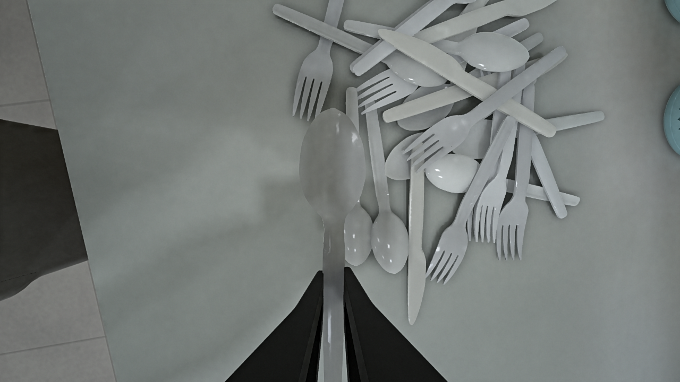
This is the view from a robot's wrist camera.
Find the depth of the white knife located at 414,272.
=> 0.18 meters.
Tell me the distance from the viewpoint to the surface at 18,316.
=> 1.03 meters.
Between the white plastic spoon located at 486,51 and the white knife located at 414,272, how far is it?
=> 0.19 meters.
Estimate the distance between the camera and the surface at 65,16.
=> 0.16 meters.
